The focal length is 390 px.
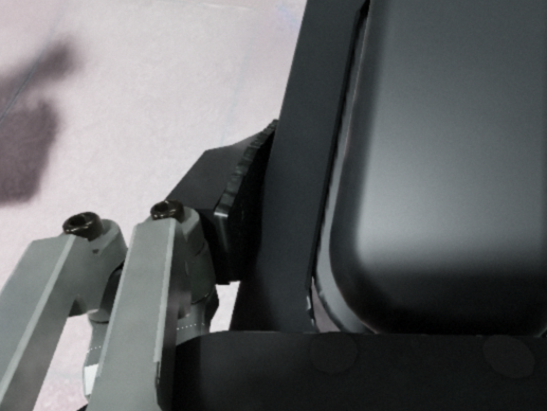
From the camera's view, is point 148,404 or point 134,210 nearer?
point 148,404

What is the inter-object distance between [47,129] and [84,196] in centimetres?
5.4

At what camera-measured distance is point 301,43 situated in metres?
0.109

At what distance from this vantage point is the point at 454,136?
0.217ft

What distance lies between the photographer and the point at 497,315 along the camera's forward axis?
0.190 ft

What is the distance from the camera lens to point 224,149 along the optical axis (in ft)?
0.335

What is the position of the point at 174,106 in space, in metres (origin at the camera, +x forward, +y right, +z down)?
(0.249, -0.056, -0.061)

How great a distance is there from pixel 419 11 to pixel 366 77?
19 millimetres

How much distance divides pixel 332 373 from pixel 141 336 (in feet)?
0.068

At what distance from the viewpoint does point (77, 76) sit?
10.69 inches

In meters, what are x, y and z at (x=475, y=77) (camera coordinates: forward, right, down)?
(0.068, 0.039, -0.025)

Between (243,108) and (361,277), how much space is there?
19.0cm

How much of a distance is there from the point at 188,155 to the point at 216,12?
4.18 inches

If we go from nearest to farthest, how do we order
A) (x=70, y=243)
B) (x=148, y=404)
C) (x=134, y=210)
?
(x=148, y=404) < (x=70, y=243) < (x=134, y=210)

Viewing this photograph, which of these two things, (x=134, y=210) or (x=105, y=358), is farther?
(x=134, y=210)

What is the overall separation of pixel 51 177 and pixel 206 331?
20.8cm

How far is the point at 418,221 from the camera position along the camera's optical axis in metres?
0.064

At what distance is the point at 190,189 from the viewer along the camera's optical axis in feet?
0.286

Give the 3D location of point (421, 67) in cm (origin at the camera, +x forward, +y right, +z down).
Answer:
(7.1, 2.9, -2.7)

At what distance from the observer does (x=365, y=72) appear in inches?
2.97

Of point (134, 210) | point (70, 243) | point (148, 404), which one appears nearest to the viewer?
point (148, 404)

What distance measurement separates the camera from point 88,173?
246 millimetres

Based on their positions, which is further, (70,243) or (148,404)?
(70,243)
